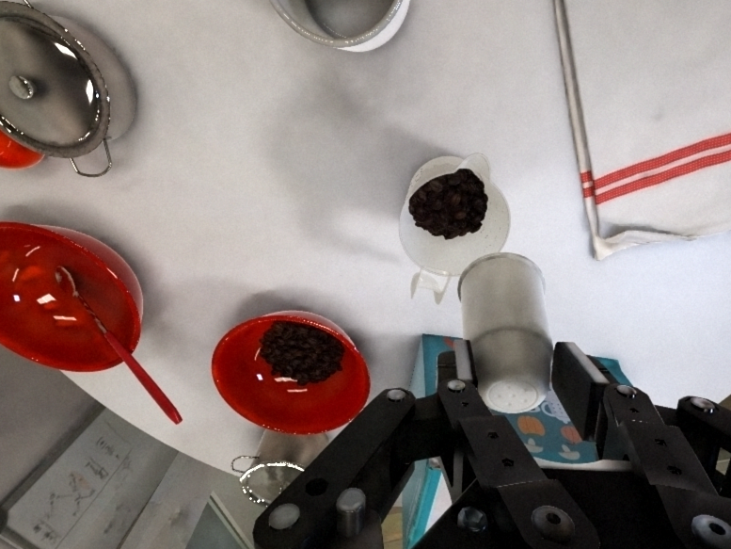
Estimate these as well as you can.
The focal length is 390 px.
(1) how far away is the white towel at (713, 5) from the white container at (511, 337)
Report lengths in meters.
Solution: 0.312 meters.
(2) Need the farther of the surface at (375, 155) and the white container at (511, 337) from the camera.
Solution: The surface at (375, 155).
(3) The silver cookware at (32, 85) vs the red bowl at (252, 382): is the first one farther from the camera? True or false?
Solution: False.
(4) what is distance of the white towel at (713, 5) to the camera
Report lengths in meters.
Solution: 0.263 meters.
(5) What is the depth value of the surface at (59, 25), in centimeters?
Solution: 29.7 centimeters.
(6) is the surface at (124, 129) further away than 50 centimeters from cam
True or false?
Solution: False.
